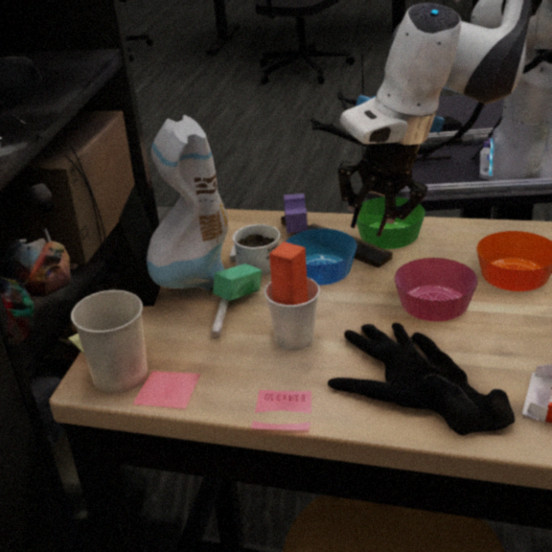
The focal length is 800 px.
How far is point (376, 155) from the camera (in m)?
1.18
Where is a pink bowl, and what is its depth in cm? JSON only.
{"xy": [452, 287], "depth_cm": 124.8}
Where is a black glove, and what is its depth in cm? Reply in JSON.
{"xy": [402, 387], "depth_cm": 104.4}
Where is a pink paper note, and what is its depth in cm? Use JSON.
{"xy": [180, 387], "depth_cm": 113.5}
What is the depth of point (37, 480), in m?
1.68
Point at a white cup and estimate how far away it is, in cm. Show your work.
Position in the image: (109, 354)
Endpoints: (105, 290), (113, 392)
Size in pixels = sqrt((113 - 105)**2 + (392 - 290)**2) = 102 px
True size ~ 14.7 cm
Distance from the camera = focal length * true size / size in pixels = 800 * 14.7 / 102 = 115.3 cm
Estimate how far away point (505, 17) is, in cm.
113.9
